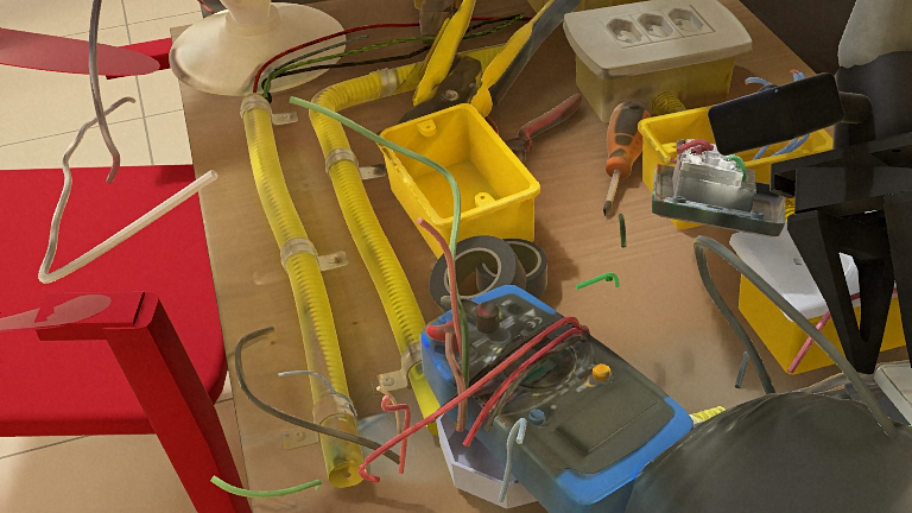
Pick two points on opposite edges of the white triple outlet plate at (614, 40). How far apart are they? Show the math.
Real size ~ 12.2 cm
Edges: (573, 48), (740, 23)
Size in the image = sqrt((740 - 573)**2 + (48 - 23)**2) = 169 px
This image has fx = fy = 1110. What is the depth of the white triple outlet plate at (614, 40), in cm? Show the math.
Depth = focal length * real size / size in the image = 1110 * 12.2 / 169 = 80.1 cm
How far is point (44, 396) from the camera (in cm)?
115.9
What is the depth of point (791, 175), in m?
0.552
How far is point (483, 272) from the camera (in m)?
0.652
